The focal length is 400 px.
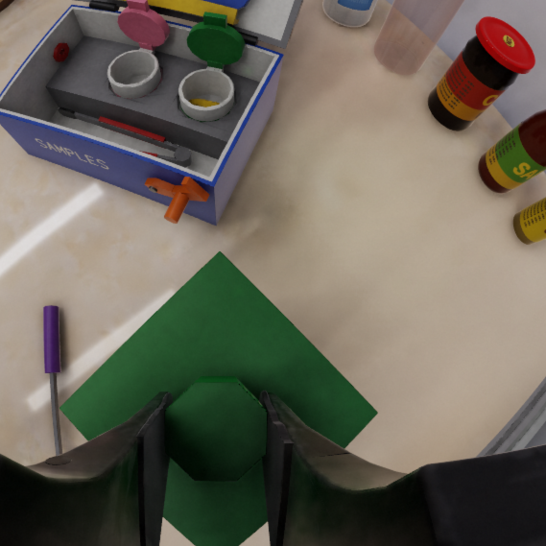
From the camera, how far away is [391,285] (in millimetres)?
366

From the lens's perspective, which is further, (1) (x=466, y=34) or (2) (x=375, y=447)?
(1) (x=466, y=34)

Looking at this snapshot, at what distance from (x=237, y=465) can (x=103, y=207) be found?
0.305 m

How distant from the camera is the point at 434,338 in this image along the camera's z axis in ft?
1.184

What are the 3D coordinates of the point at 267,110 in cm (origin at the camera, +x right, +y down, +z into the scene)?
(-0.3, -15.2, 35.2)

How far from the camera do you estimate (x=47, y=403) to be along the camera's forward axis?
304 millimetres

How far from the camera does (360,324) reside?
1.162 feet

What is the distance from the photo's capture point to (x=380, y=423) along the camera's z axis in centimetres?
33.8

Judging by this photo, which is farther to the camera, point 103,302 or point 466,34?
point 466,34

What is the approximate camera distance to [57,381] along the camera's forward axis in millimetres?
310

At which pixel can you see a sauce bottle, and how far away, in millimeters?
[496,173], 374 millimeters

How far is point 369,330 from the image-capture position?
0.354 metres

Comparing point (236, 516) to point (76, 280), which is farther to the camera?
point (76, 280)

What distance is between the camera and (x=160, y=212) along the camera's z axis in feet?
1.158

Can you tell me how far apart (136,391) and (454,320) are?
1.063 ft

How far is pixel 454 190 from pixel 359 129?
121mm

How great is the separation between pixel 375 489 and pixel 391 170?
389 millimetres

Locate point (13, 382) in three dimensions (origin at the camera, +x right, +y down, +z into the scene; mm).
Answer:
(-240, 100, 303)
